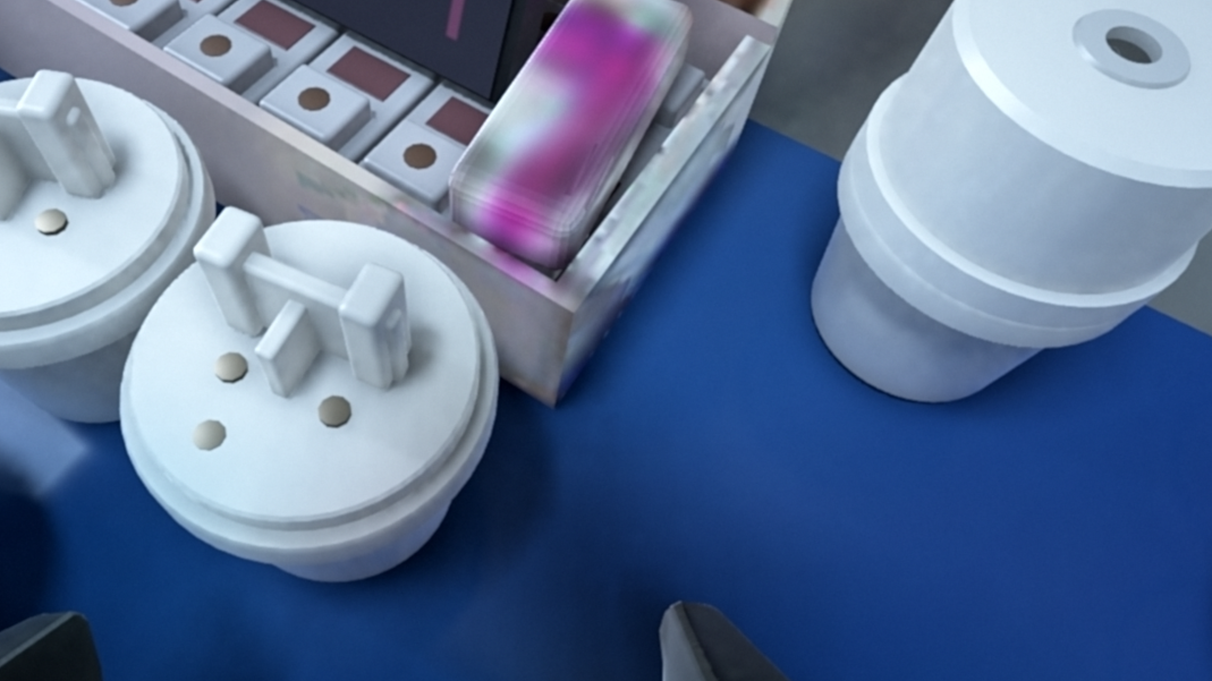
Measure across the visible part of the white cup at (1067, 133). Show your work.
True span: about 4.3 cm
Edge pixels: (934, 32), (1203, 236)
Span in pixels = sqrt((1203 - 934)^2 + (236 - 32)^2) = 338 px
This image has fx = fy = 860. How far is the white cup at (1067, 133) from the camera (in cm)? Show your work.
Distance from the camera = focal length * true span / span in pixels = 860 * 4.3 / 338 = 10.9 cm
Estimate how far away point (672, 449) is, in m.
0.15
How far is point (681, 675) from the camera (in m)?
0.08
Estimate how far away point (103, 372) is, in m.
0.13
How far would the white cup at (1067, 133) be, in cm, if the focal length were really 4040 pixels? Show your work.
Distance from the camera = focal length * true span / span in pixels = 4040 * 4.3 / 338 = 51.4 cm
